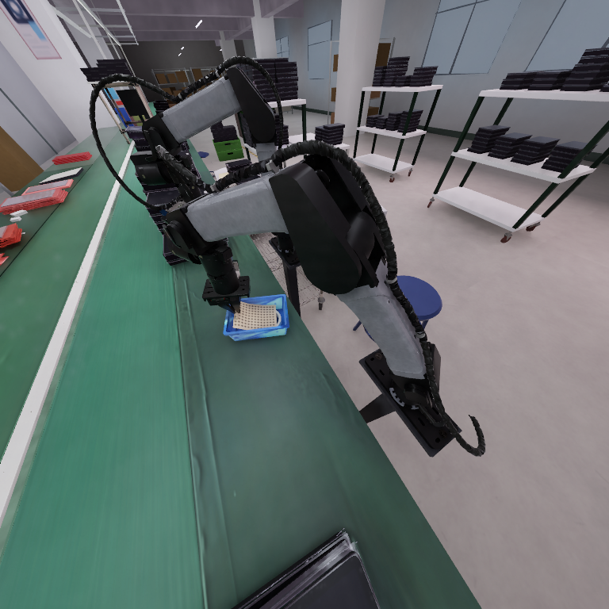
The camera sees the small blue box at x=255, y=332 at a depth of 19 in.
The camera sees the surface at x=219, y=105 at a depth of 16 in.
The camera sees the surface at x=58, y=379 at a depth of 18 in.
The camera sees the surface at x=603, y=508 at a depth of 30 in.
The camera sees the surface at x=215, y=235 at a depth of 10 in.
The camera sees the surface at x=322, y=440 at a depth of 15 in.
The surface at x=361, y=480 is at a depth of 13 in.
